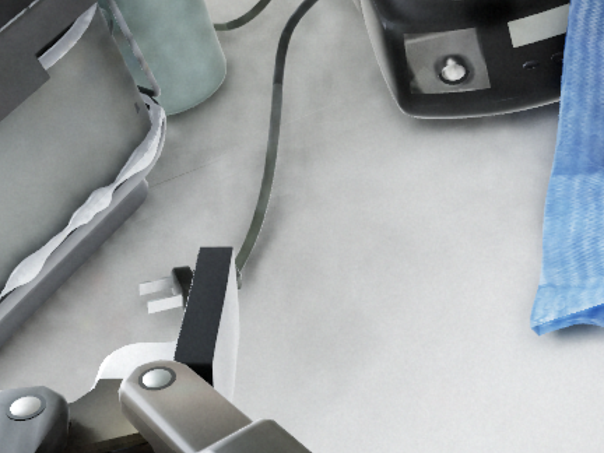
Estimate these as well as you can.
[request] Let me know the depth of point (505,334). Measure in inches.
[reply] The camera is 14.0 in from point (505,334).
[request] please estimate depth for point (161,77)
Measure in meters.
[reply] The camera is 0.505 m from point (161,77).
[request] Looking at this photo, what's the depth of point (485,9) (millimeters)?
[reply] Point (485,9) sits about 419 mm away.
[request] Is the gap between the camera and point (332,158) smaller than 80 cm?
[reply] Yes
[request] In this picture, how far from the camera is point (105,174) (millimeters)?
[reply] Maybe 436 mm.
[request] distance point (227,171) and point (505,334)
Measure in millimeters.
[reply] Roughly 185 mm in a straight line.
